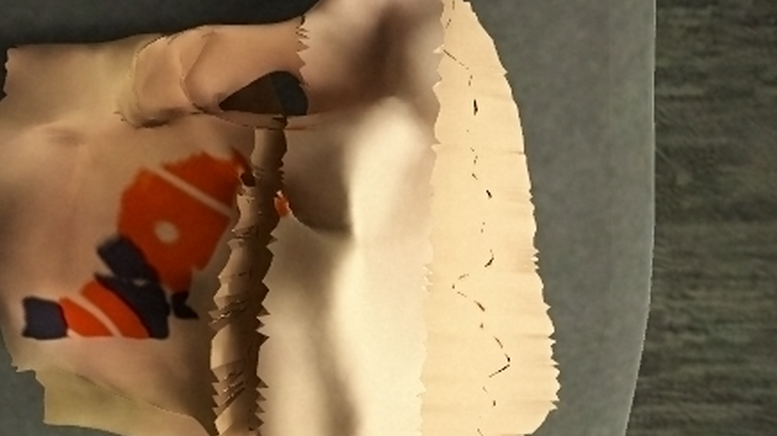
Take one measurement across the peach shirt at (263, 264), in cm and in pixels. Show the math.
Real size ≈ 21.8 cm
Edges: (12, 361), (525, 165)
Size in pixels = √((525 - 12)² + (361 - 165)²) = 549 px
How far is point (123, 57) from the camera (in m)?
0.238
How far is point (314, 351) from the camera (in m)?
0.196
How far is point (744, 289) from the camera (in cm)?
95.7
